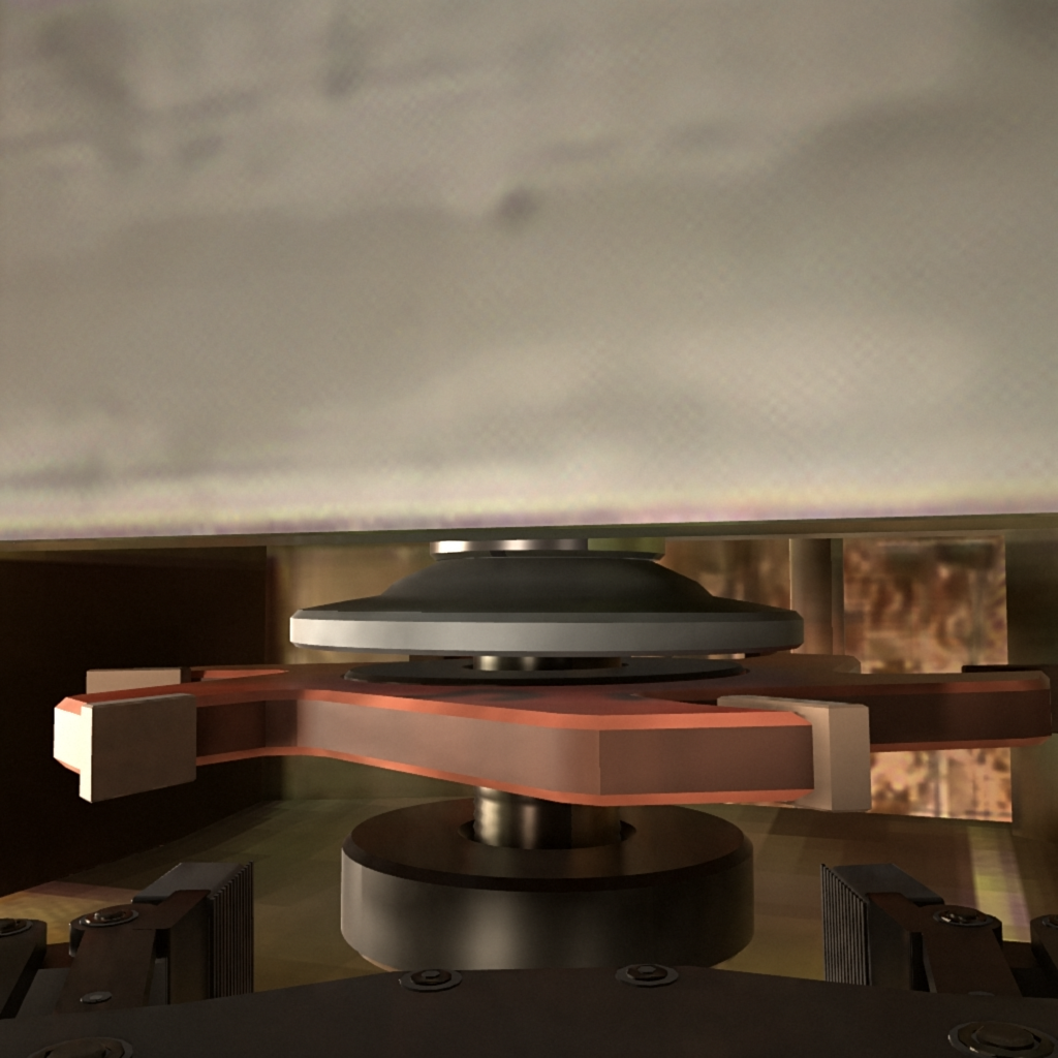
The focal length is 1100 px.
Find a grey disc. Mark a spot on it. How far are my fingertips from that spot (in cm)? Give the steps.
Where the fingertips would meet: pixel (538, 922), depth ~ 14.0 cm
Grey disc: pixel (494, 588), depth ~ 16.2 cm
Ahead = object depth - fingertip depth = 16.2 - 14.0 = 2.2 cm
Right of the fingertips ~ -0.6 cm
Down from the fingertips ~ -4.1 cm
Straight-line distance = sqrt(ahead**2 + right**2 + down**2) = sqrt(2.2**2 + (-0.6)**2 + (-4.1)**2) = 4.7 cm
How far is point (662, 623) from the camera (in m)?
0.148
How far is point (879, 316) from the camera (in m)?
0.122
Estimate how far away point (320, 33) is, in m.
0.150
